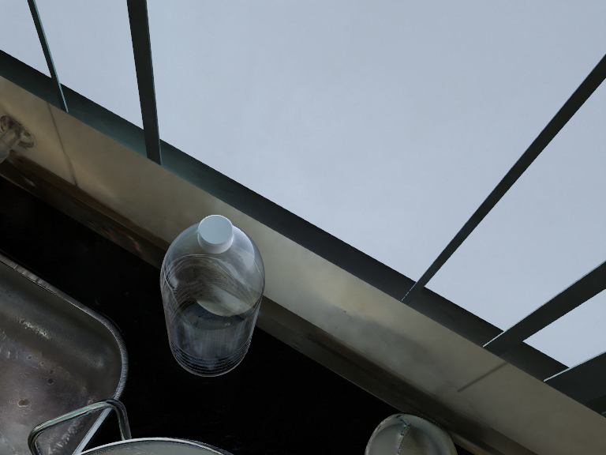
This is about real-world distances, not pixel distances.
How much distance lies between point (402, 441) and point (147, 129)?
507 mm

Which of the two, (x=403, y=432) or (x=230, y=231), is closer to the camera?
(x=230, y=231)

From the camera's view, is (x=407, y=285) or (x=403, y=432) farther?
(x=403, y=432)

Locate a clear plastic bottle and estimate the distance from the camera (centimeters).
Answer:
(206, 299), 53.5 centimeters

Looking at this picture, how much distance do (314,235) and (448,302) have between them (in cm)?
15.8

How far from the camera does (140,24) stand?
46.7 centimetres

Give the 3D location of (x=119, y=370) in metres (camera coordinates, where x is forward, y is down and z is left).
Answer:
(0.829, 0.204, 0.262)

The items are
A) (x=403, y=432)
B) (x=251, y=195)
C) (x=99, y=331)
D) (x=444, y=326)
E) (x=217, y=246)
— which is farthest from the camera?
(x=99, y=331)

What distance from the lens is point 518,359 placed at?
591 millimetres

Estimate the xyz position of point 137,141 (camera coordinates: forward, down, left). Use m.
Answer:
(0.645, -0.096, 0.184)

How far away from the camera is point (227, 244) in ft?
1.653

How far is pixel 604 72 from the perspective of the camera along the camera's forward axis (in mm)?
307

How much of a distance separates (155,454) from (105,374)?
269mm

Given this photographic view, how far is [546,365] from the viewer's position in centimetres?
59.3

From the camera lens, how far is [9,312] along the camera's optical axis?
2.863 feet

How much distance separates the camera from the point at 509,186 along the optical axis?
15.89 inches

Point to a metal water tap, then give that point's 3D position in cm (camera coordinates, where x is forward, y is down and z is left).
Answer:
(11, 133), at (73.7, -11.9, 37.1)

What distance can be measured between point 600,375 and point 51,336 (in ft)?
2.390

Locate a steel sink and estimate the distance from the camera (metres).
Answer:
(48,310), 0.853 metres

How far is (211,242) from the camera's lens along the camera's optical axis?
0.496 meters
